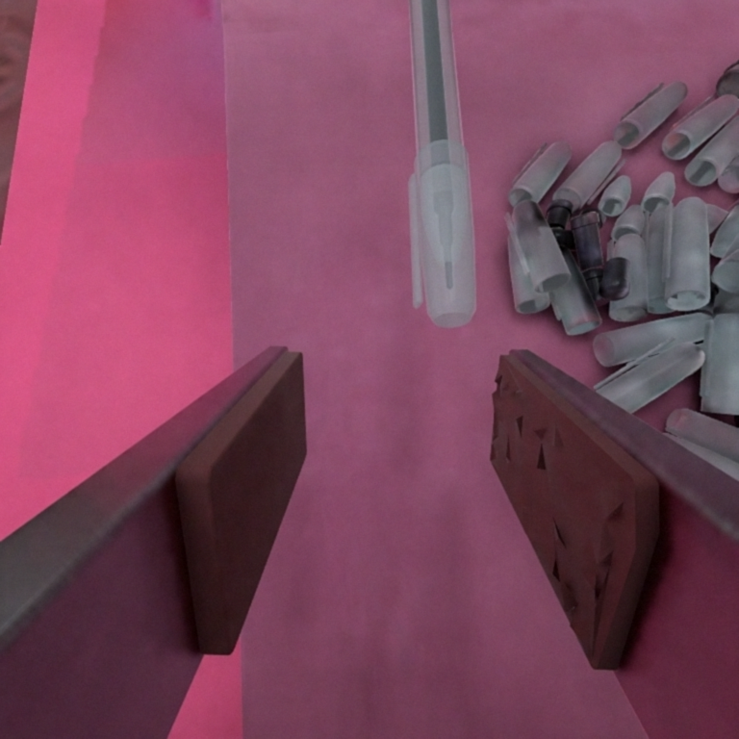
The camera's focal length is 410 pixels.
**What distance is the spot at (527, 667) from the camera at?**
11.0cm.

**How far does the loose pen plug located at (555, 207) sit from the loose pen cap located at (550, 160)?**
1.8cm.

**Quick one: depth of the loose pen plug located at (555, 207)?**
14.6cm.

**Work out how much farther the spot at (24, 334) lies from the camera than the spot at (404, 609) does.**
3.5cm.

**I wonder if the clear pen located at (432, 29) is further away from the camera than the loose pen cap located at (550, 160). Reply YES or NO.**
NO.

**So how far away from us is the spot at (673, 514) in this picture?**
3.3cm.

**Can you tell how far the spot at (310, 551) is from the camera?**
12.1cm.

